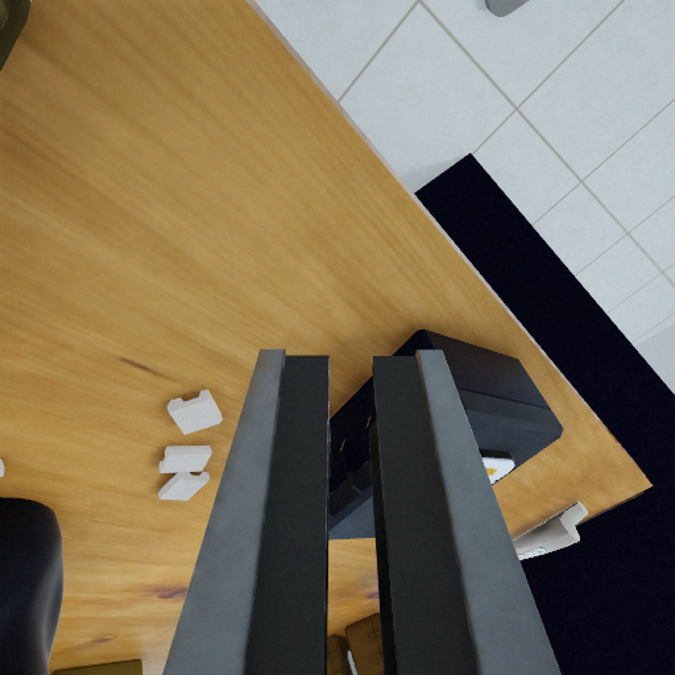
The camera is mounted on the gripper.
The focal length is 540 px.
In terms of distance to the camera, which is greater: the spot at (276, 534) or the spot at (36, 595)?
spot at (36, 595)
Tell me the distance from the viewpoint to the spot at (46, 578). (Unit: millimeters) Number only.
256
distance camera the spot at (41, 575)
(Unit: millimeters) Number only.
250
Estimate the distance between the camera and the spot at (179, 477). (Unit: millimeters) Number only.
290
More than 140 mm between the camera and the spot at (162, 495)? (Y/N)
Y
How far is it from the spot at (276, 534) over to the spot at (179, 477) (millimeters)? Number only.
245
